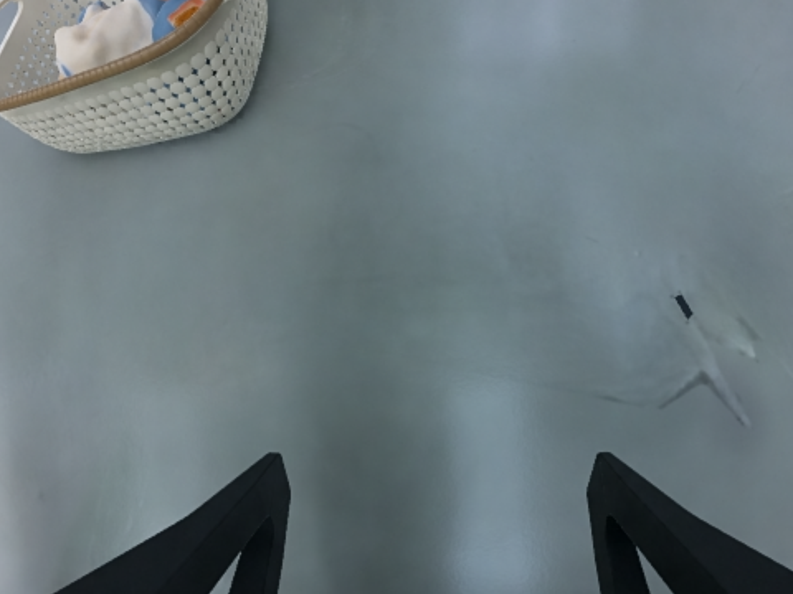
For the tool to point directly at point [428, 537], does it move up or down in the camera picture?
down
For the tool to point directly at point [309, 563], does it move up or down in the camera picture?
down
how far till the fingertips are even with point [519, 179]
353 mm
Is the target, point [309, 563], left or right of where the fingers are?
left
how far is point [309, 563] in front of gripper along the direction its pointing
145 mm
How far forward is point [428, 537], measured from the fingertips along where the gripper points?
161 mm
